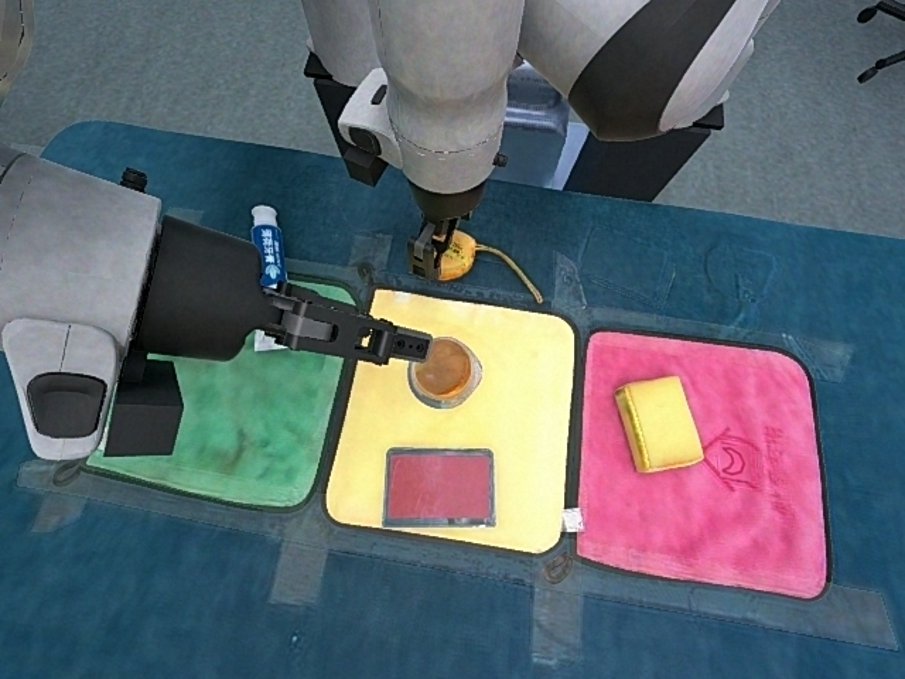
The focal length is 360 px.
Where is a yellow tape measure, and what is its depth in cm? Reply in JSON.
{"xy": [458, 258], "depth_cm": 47.5}
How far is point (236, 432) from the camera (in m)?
0.439
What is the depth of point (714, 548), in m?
0.411
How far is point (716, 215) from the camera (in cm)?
52.7
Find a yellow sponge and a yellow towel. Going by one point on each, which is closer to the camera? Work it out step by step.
Yellow sponge: pixel (656, 425), depth ≈ 41.2 cm
Yellow towel: pixel (516, 340), depth ≈ 47.2 cm
Comparison: 41.2 < 47.2
Closer: yellow sponge
